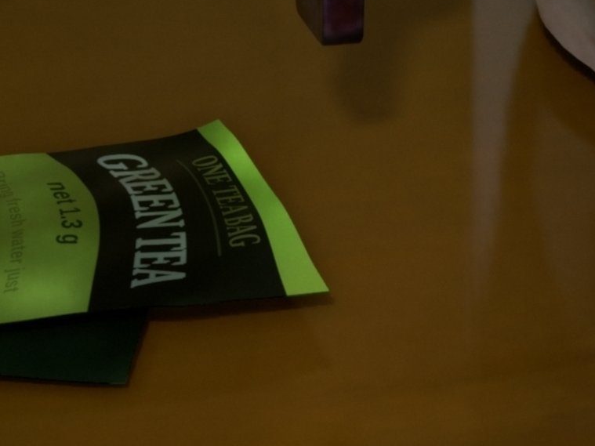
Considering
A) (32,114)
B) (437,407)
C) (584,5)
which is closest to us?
(437,407)

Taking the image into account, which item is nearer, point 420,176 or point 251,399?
point 251,399

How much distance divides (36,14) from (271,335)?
0.472ft

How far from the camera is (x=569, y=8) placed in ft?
1.932

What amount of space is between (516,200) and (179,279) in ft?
0.240

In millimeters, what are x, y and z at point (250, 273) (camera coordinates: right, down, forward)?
(-8, 9, 535)

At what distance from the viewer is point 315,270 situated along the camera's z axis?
537mm

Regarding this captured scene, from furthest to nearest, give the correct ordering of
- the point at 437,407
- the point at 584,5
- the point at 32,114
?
the point at 32,114
the point at 584,5
the point at 437,407

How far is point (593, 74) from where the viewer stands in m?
0.617

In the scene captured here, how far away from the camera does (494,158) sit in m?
0.587

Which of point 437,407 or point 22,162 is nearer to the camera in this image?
point 437,407

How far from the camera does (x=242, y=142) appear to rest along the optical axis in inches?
23.54

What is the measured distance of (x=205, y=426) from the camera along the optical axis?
509 millimetres

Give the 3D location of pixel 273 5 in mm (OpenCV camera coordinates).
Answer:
(-5, -45, 653)

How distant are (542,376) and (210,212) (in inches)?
2.80

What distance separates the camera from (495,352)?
0.526 metres

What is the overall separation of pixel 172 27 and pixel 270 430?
0.158 metres

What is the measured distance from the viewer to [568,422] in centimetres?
50.5

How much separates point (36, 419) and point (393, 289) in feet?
0.232

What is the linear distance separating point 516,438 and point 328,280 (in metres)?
0.061

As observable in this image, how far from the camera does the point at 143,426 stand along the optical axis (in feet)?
1.671

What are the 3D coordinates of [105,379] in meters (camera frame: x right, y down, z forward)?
(-0.032, 0.026, 0.518)

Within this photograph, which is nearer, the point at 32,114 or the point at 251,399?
the point at 251,399
